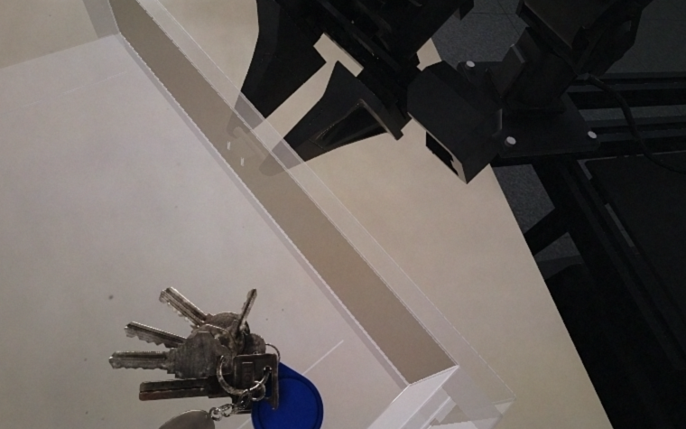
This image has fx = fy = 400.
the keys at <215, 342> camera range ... 179 mm
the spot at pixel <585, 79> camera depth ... 398 mm
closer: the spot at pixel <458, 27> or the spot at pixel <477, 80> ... the spot at pixel <477, 80>
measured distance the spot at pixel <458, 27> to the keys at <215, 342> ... 1979 mm
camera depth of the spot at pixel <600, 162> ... 434 mm
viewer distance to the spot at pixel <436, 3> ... 188 mm
